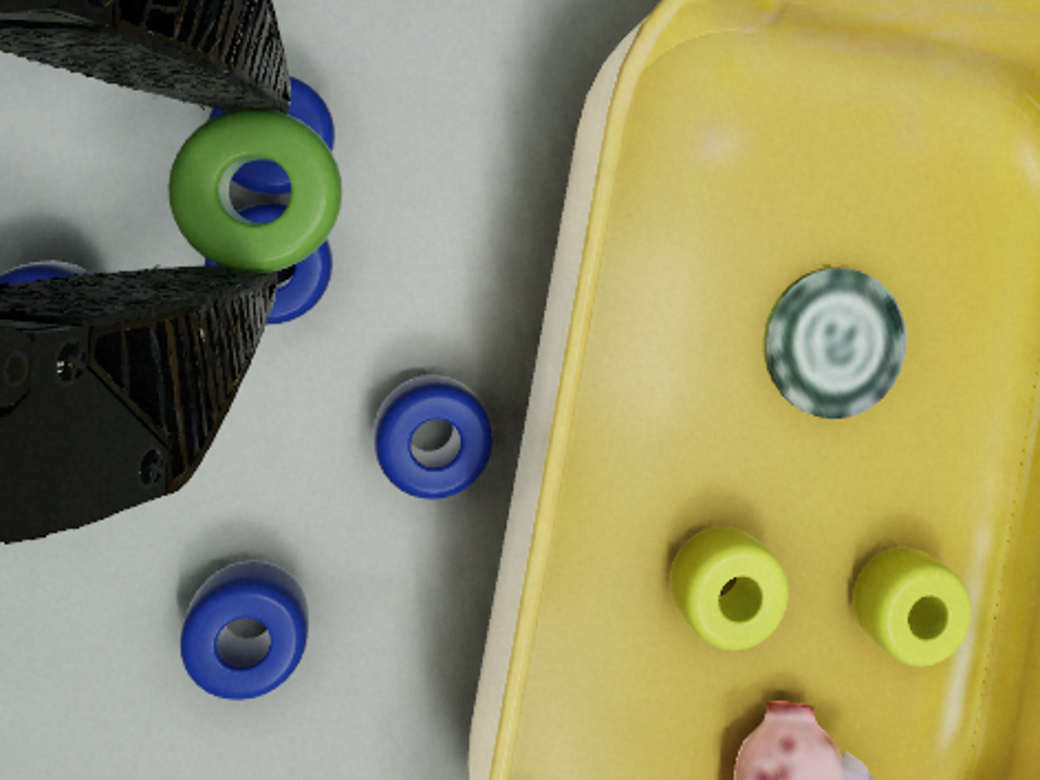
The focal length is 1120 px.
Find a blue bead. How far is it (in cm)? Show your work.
Location: (278, 600)
Edge pixels: (244, 561), (244, 700)
Size in pixels = 700 - 561 = 139 px
Real size ≈ 3.0 cm
Depth = focal length × real size / size in pixels = 1120 × 3.0 / 139 = 24.2 cm
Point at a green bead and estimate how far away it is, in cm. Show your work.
Location: (219, 232)
Edge pixels: (167, 190), (341, 190)
Size in pixels = 341 - 167 = 174 px
Real size ≈ 2.7 cm
Depth = focal length × real size / size in pixels = 1120 × 2.7 / 174 = 17.4 cm
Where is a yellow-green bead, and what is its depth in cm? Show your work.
Location: (699, 585)
Edge pixels: (685, 544), (773, 632)
Size in pixels = √((773 - 685)² + (632 - 544)²) = 124 px
Real size ≈ 3.1 cm
Depth = focal length × real size / size in pixels = 1120 × 3.1 / 124 = 28.0 cm
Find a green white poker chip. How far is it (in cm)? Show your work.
Location: (829, 375)
Edge pixels: (833, 266), (833, 418)
Size in pixels = 418 - 266 = 152 px
Real size ≈ 4.1 cm
Depth = focal length × real size / size in pixels = 1120 × 4.1 / 152 = 30.2 cm
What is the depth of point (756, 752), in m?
0.289
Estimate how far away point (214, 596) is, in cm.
25.3
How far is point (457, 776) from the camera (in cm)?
28.7
